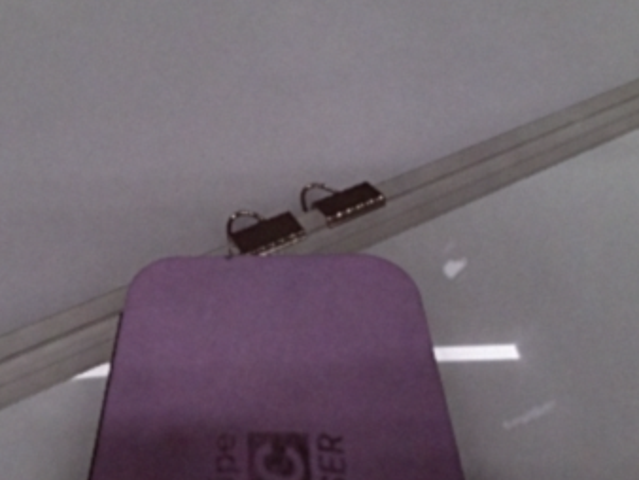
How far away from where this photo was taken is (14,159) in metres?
0.135

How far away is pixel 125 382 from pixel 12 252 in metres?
0.086

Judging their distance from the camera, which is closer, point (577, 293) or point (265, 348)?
point (265, 348)

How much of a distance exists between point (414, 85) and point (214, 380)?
157 millimetres

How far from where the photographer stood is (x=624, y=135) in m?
0.156

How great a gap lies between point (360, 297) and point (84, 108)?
0.144 metres

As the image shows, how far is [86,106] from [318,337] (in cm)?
14.6

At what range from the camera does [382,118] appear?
16.9 centimetres

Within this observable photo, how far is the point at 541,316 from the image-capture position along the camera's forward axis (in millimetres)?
107

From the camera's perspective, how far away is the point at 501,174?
136 millimetres

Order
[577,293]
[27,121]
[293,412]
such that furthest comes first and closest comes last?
[27,121]
[577,293]
[293,412]

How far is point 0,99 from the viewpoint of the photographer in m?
0.156

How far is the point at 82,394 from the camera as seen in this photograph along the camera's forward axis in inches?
3.07

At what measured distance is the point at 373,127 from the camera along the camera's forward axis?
0.165 metres

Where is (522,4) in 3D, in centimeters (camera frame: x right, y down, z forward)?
(8.9, -10.5, 23.5)

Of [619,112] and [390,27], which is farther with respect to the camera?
[390,27]

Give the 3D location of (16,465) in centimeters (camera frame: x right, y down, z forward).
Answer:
(-6.0, 4.4, 6.7)

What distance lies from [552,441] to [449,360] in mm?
24

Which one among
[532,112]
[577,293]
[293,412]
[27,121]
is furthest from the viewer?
[532,112]

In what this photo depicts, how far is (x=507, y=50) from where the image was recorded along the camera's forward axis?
0.679 ft

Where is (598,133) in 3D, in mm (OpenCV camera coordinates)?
(82, -30, 153)

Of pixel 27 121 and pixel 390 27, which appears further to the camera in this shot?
pixel 390 27

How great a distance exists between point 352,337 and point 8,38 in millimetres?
217
